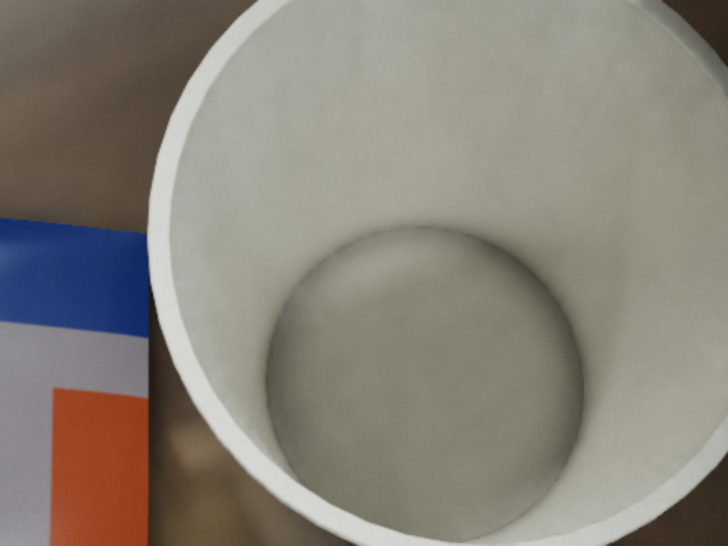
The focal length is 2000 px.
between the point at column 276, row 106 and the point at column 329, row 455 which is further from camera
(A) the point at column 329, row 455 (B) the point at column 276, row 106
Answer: A
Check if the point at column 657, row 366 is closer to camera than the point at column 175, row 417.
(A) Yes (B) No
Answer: A
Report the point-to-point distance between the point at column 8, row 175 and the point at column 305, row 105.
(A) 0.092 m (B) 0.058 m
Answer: A
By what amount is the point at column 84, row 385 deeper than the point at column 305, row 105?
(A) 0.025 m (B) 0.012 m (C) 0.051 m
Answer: C
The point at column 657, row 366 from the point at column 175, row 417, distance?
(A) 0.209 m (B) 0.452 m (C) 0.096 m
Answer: C
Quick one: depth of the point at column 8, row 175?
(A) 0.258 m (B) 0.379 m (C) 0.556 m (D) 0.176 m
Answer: B
